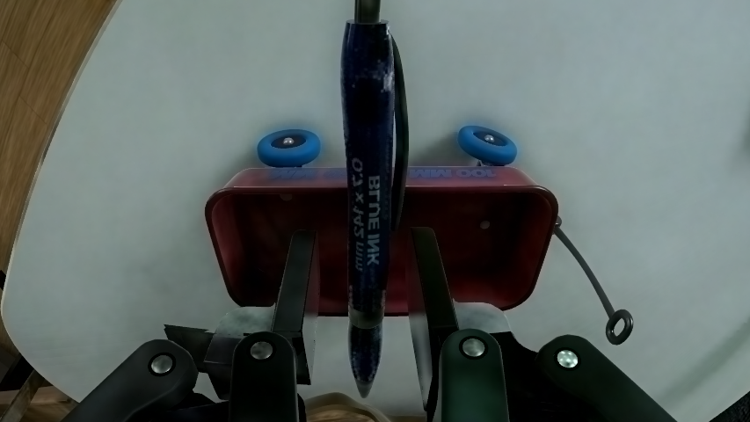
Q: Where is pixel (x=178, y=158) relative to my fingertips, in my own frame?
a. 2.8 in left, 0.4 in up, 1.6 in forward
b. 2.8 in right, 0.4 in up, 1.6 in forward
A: a
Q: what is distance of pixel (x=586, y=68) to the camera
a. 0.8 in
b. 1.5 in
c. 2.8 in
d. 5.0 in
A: d
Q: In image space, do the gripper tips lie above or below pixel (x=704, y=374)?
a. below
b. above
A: b
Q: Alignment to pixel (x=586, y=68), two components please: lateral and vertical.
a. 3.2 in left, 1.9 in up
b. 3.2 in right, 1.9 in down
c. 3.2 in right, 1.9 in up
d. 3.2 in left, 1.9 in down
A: c
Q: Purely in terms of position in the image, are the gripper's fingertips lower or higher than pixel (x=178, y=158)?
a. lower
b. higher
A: a
